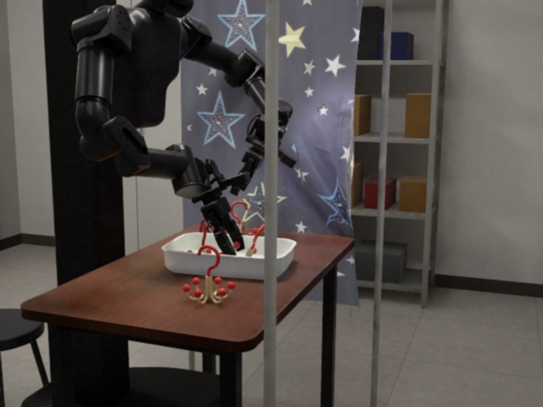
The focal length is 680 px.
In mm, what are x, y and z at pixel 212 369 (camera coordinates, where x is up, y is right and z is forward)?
(-618, -220, 2542)

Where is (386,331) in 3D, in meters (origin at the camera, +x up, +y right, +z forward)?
(-0.655, 0.590, 3.501)

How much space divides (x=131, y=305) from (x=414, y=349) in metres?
1.97

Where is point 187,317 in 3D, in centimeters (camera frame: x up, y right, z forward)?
(-26.1, -19.3, 156.2)

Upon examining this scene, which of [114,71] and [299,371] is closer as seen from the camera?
[114,71]

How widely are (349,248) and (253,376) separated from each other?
98.5 centimetres

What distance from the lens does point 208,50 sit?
219.9cm

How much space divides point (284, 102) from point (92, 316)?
3.299 ft

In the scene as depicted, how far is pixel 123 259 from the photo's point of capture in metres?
2.04

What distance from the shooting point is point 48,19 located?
193.8 cm

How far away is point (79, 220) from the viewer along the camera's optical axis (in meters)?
2.02

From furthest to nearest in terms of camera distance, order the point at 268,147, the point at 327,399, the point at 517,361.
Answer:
the point at 517,361
the point at 327,399
the point at 268,147

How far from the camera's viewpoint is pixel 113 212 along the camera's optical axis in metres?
2.07

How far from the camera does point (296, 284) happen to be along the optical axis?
181.5 centimetres

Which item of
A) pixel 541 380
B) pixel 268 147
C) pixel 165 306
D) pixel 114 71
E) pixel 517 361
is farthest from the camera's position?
pixel 517 361

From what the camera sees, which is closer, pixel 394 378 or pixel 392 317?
pixel 394 378

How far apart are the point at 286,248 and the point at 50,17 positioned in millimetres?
950

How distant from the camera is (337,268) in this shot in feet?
7.66

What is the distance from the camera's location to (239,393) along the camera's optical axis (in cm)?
152.4

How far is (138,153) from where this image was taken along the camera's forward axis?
1.60 m

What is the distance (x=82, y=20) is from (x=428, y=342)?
2362 millimetres

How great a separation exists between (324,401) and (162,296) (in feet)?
3.11
